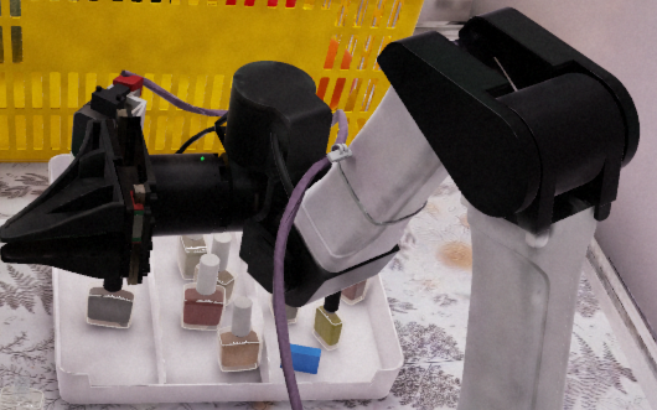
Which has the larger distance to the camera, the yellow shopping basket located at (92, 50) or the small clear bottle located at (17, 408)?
yellow shopping basket
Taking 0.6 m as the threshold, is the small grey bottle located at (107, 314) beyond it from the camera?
yes
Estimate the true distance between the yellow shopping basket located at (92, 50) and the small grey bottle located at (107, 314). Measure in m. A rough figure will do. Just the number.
0.2
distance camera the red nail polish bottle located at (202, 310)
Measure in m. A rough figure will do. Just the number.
1.2
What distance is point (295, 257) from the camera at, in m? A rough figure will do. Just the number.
1.0
